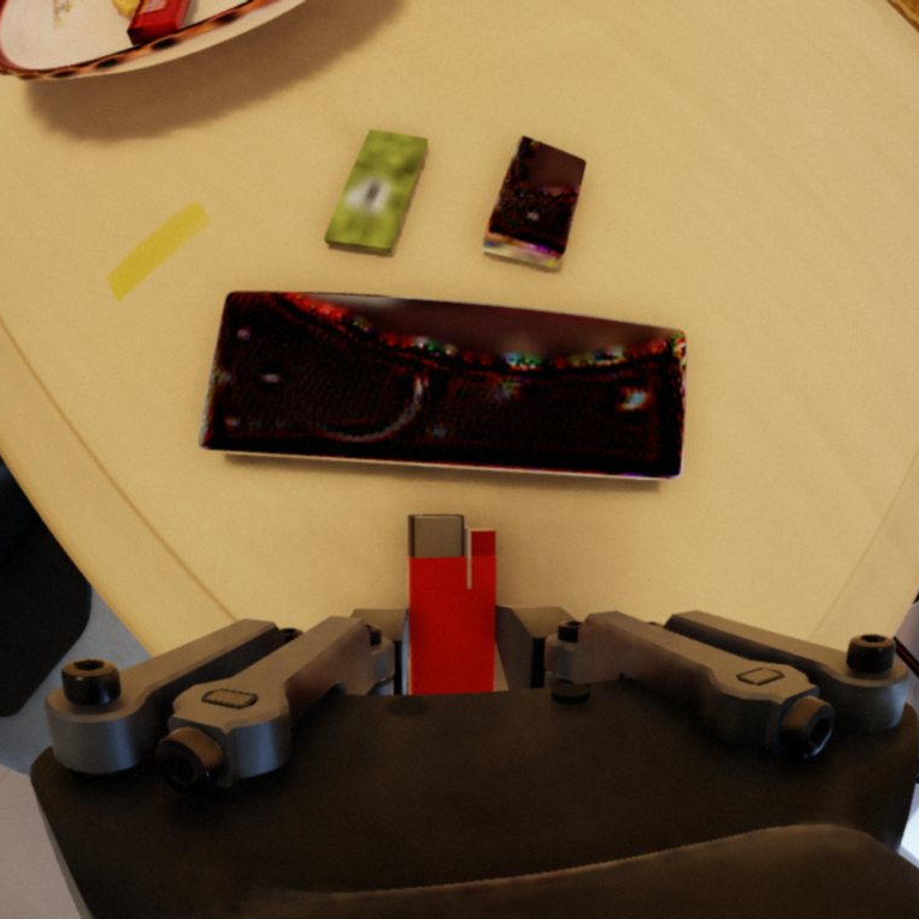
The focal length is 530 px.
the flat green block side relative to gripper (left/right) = left
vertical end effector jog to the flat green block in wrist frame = up 0.16 metres
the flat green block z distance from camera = 0.17 metres
